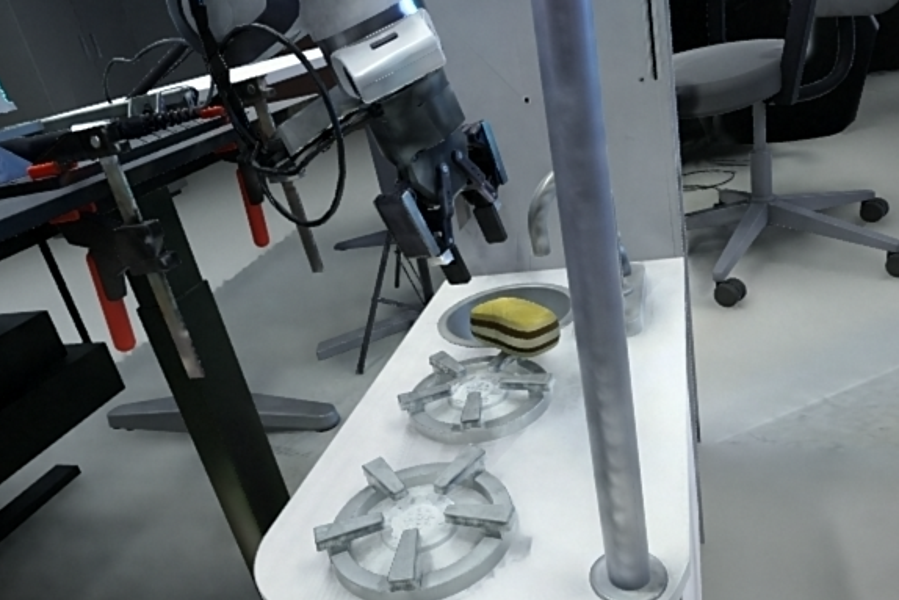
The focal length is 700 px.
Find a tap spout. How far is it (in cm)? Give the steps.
Location: (542, 235)
Endpoints: (537, 256), (544, 178)
Apparent size = sqrt((544 - 537)^2 + (256 - 178)^2) = 78 px
Real size ≈ 7.5 cm
Distance from the camera = focal length * real size / apparent size = 700 * 7.5 / 78 = 67.3 cm
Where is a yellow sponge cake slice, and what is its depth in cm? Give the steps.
Location: (533, 334)
Endpoints: (471, 311), (558, 340)
Apparent size = sqrt((558 - 471)^2 + (340 - 311)^2) = 92 px
Real size ≈ 8.7 cm
Distance from the camera = focal length * real size / apparent size = 700 * 8.7 / 92 = 66.2 cm
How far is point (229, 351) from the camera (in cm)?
90.0
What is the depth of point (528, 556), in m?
0.451
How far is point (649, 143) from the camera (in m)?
0.793
